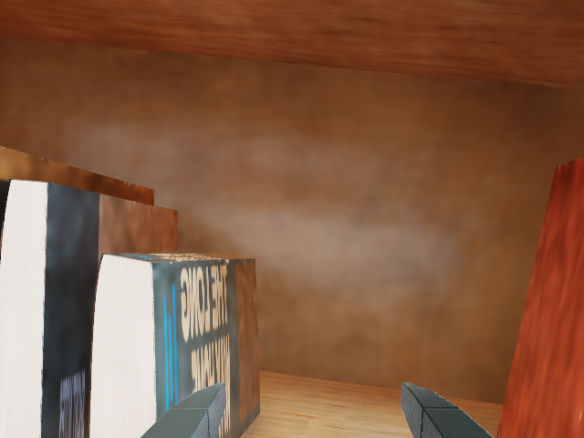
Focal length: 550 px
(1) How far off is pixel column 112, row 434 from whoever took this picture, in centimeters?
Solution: 23.0 centimeters
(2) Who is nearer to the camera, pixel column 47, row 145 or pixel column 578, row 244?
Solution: Pixel column 578, row 244
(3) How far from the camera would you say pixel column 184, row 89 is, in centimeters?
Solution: 54.7 centimeters
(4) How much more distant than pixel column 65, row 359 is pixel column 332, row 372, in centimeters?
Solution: 25.3 centimeters
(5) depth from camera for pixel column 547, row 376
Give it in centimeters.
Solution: 32.7 centimeters
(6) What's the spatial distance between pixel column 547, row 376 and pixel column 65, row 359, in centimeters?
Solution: 26.9 centimeters
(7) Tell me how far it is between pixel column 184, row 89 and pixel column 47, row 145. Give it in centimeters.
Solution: 14.9 centimeters
